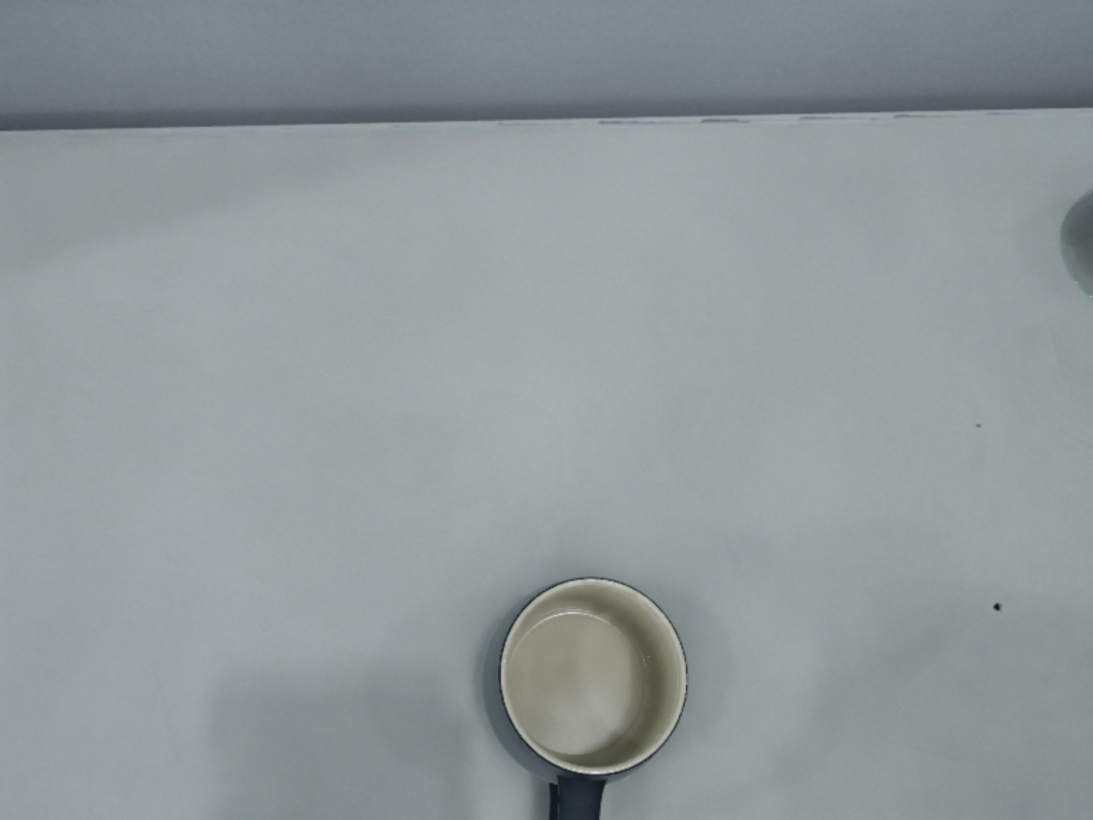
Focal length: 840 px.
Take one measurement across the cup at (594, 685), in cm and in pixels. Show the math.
Real size ≈ 9.4 cm
Edges: (502, 747), (676, 632)
Size in pixels = sqrt((676 - 502)^2 + (747 - 632)^2) = 209 px
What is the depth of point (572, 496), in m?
0.471
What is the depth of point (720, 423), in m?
0.493
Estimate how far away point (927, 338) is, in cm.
52.3
